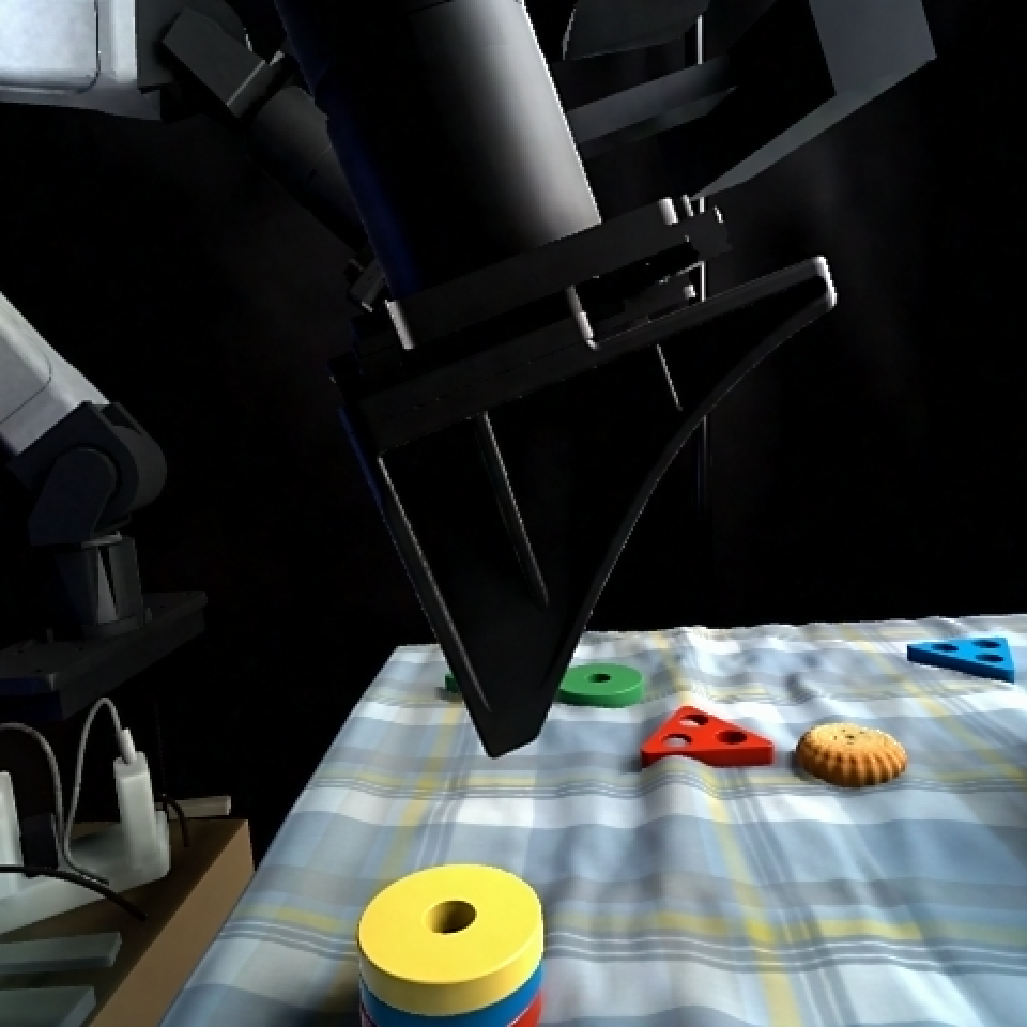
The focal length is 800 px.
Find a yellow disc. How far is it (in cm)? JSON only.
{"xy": [403, 927], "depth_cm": 19.3}
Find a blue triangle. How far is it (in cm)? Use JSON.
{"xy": [998, 666], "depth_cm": 37.9}
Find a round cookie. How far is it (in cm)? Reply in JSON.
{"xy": [876, 760], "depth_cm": 29.2}
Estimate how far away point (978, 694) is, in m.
0.360
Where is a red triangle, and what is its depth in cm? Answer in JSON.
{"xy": [752, 749], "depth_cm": 31.4}
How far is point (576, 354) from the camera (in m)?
0.151
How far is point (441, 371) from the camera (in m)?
0.148
